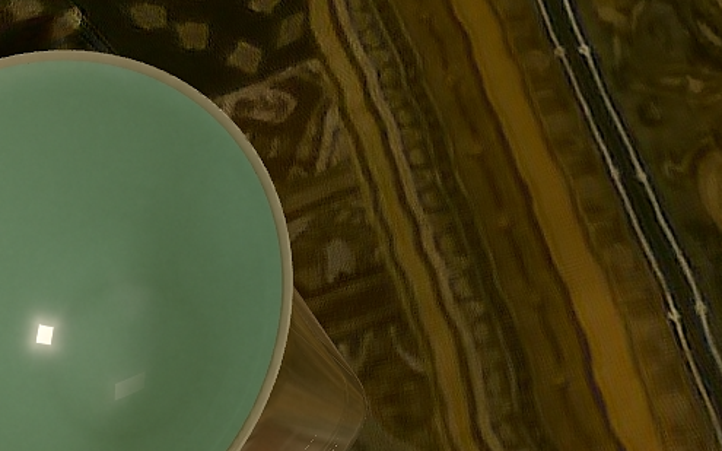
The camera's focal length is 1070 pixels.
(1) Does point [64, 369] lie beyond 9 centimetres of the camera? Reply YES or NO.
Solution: YES.
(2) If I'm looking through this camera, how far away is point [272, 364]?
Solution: Approximately 15.3 centimetres.
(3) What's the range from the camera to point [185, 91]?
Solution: Approximately 16.8 centimetres.
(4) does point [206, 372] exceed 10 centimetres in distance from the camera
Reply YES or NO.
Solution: YES.
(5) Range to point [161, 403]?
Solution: Approximately 20.0 centimetres.
